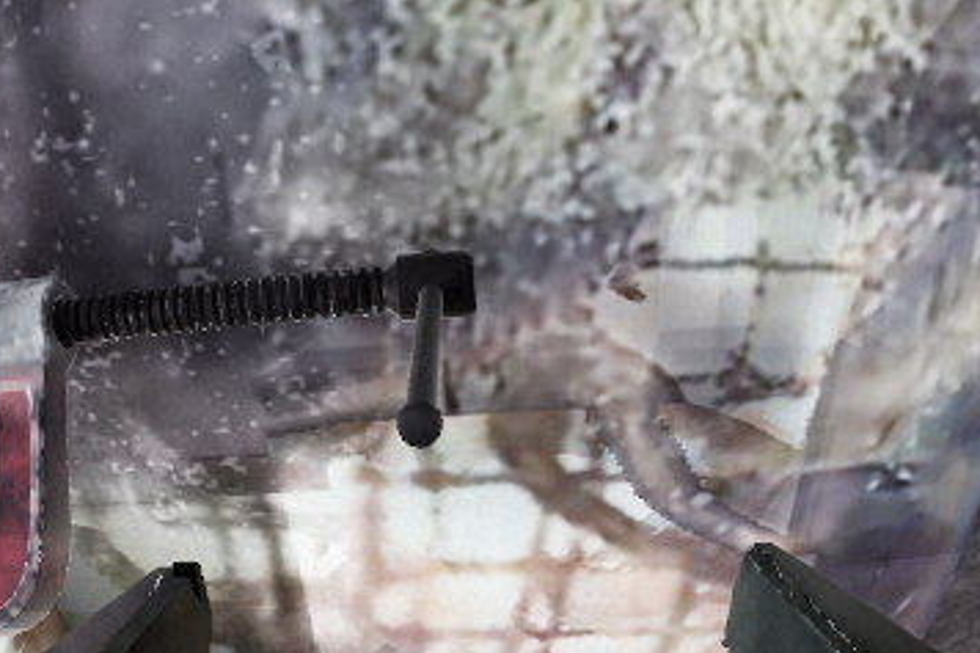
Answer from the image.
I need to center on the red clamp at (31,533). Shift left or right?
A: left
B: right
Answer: A
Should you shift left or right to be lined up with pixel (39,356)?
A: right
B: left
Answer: B
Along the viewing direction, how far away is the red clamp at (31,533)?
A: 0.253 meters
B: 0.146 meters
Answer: B
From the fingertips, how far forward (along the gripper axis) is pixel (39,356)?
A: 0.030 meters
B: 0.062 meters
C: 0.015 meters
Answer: B
